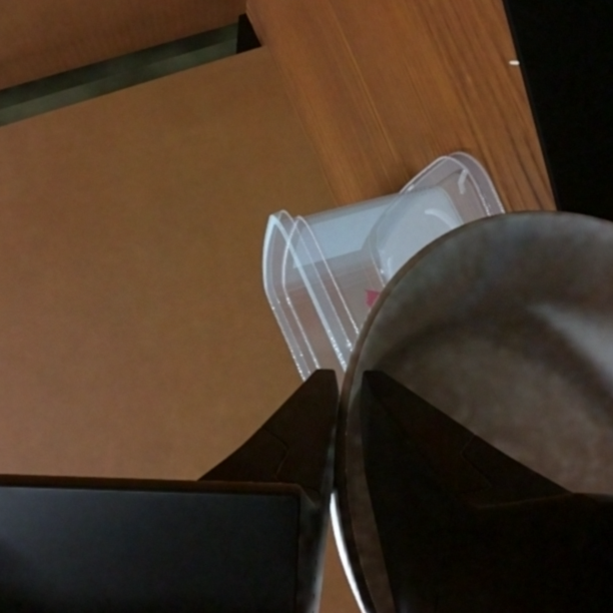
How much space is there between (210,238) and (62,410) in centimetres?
20.8

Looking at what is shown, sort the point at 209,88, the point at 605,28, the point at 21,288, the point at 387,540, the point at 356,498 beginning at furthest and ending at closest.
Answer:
the point at 209,88, the point at 21,288, the point at 605,28, the point at 356,498, the point at 387,540

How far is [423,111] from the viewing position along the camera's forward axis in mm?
306

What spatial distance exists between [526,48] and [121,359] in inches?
16.62

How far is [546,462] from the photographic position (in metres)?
0.147

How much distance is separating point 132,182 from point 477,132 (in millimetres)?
350

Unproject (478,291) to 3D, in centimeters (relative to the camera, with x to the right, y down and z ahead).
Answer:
(4.7, -0.4, 14.3)

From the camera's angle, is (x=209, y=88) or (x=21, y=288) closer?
(x=21, y=288)

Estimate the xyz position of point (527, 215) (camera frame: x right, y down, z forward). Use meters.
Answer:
(0.051, -0.021, 0.121)

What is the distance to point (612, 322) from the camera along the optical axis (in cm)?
14.5

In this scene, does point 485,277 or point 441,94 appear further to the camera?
point 441,94

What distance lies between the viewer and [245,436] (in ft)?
1.607

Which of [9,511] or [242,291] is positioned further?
[242,291]

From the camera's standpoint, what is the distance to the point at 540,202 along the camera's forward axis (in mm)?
242

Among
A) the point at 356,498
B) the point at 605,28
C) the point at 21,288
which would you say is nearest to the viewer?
the point at 356,498

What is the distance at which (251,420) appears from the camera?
0.492 meters

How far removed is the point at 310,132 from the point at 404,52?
8.83 inches

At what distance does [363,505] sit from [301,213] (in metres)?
0.419

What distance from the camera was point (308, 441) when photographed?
0.238ft

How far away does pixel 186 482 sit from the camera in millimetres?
38

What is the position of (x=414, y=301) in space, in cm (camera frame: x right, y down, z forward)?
(2.7, -0.1, 12.9)

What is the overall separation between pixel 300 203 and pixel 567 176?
37.6 centimetres

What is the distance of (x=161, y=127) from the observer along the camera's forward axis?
513 millimetres
